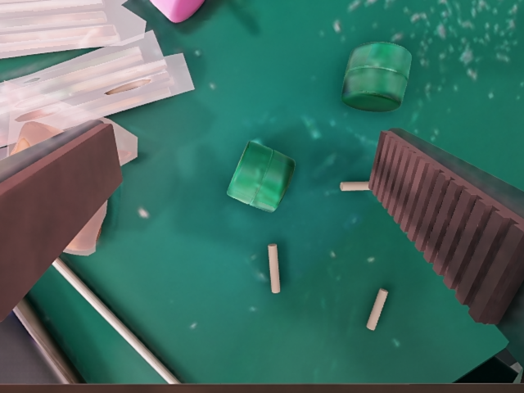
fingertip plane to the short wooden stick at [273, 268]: 0.038 meters
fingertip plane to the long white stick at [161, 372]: 0.011 meters
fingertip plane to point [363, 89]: 0.053 meters
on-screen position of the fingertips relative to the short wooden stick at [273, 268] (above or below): above
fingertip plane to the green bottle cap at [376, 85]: 0.052 meters
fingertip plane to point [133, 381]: 0.011 meters
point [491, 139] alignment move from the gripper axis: 0.156 meters to the right / 0.025 meters down
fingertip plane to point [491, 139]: 0.081 meters
